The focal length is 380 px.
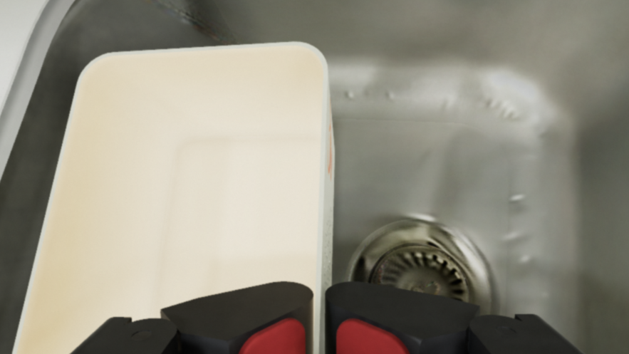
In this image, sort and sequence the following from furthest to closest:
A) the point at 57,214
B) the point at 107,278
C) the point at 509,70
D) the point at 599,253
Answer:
the point at 509,70
the point at 599,253
the point at 107,278
the point at 57,214

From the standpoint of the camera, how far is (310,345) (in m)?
0.147

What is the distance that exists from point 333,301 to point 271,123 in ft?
0.454

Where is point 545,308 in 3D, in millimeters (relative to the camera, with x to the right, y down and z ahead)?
(161, 92, 268)

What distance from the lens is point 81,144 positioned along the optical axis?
18.5 cm

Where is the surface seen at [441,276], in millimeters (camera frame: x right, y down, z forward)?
(103, 82, 312)

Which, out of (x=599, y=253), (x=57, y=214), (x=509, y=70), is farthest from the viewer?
(x=509, y=70)

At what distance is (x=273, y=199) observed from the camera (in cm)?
25.3

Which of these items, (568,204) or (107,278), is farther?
(568,204)

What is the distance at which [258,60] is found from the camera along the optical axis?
0.187 meters

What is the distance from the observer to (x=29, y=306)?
154mm

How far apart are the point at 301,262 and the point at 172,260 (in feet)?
0.286

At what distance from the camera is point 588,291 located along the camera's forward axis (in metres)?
0.244

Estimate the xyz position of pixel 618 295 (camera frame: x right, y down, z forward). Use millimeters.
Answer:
(170, 67, 216)

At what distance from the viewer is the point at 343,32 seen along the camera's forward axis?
30.7 cm

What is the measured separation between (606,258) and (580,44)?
13.3 centimetres

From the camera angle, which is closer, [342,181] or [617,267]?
[617,267]

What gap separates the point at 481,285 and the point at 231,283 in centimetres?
18.7

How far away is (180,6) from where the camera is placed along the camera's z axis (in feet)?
0.999

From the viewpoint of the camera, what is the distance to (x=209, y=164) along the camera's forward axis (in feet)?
0.876

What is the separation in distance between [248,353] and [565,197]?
260 millimetres

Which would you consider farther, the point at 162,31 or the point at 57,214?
the point at 162,31

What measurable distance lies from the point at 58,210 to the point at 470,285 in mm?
275
